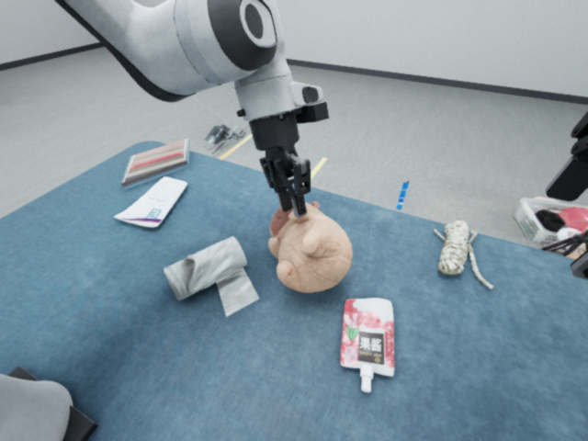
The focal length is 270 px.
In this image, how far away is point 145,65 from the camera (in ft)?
1.036

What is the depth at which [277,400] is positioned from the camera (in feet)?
1.293

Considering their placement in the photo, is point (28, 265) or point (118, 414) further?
point (28, 265)

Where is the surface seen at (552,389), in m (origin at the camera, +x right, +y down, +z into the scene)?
(0.392, 0.256, 0.407)

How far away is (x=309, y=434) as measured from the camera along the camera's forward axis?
14.41 inches

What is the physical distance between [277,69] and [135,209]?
0.510 metres

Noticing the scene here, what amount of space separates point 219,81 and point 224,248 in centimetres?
29.8

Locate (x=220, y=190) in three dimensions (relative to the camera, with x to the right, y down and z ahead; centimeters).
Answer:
(-20.5, -8.4, 75.2)

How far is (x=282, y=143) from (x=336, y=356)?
1.155 feet

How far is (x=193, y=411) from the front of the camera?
384mm

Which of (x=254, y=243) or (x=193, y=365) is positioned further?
(x=254, y=243)

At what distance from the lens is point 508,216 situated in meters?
1.777

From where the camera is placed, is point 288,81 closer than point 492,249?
Yes

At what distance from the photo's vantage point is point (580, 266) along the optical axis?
0.177 meters

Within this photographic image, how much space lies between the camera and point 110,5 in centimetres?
27.8

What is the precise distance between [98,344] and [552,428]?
69.6 cm

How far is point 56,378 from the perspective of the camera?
1.352ft
